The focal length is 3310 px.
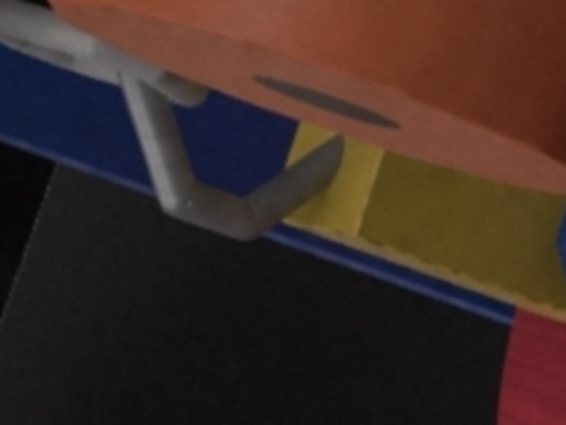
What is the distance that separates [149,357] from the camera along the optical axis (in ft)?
2.603

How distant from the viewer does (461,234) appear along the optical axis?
1.369 feet

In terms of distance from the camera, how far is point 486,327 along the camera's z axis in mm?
671

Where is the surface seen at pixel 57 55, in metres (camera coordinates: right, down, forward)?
(-0.028, -0.019, 0.410)

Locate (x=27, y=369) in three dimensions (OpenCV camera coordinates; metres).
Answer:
(-0.065, 0.040, 0.849)

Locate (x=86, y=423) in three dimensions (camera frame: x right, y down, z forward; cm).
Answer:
(-4.8, 5.1, 81.1)

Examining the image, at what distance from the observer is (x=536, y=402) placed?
495mm

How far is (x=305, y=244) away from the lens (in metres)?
0.509

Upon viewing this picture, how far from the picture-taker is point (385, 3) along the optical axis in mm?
230

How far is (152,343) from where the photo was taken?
2.607 feet

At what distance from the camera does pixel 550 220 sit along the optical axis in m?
0.424

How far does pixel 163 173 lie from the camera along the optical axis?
1.332 ft
